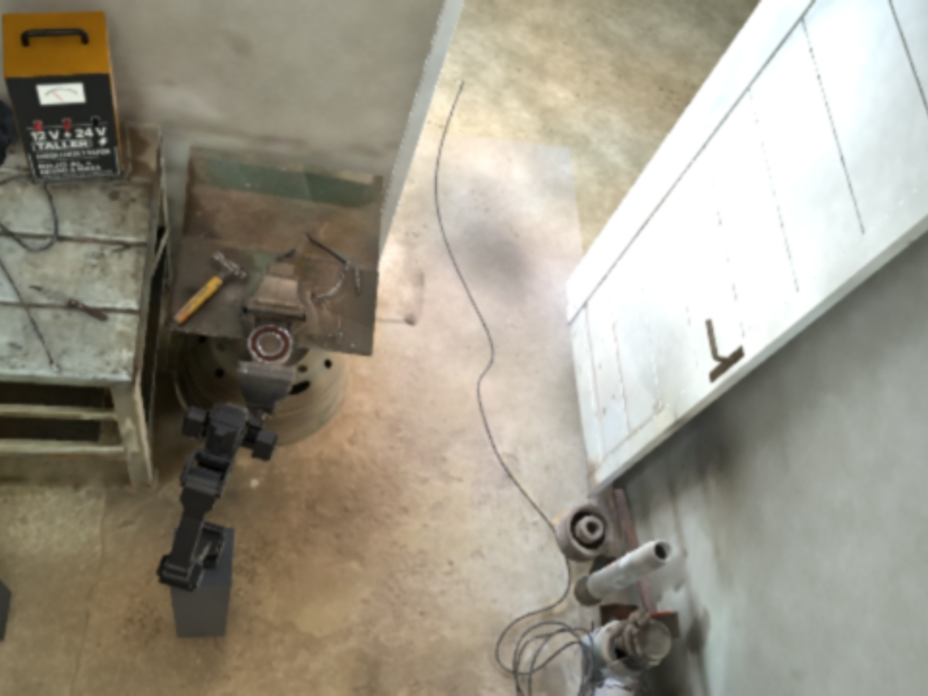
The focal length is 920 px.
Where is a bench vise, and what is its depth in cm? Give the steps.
Pixel: (275, 300)
Edges: (249, 301), (301, 308)
Span in pixels = √((301 − 249)² + (308 − 301)²) = 52 px
Physical span ≈ 11.9 cm
Distance from the camera = focal length × physical span / span in pixels = 920 × 11.9 / 52 = 210.5 cm
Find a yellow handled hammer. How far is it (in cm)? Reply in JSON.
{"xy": [232, 271], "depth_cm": 232.3}
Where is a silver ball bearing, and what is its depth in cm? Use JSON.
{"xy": [275, 331], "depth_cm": 216.3}
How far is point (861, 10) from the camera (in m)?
2.015
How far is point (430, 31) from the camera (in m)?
2.325
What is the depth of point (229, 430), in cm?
171.0
